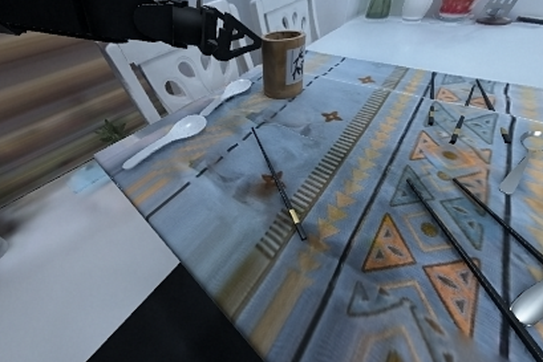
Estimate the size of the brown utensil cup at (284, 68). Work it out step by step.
Actual span ≈ 14.9 cm
Opposite edges: (284, 30), (284, 99)
Span in pixels = 99 - 30 = 69 px
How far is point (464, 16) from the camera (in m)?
0.749
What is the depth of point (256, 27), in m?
0.683
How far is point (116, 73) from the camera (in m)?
0.432
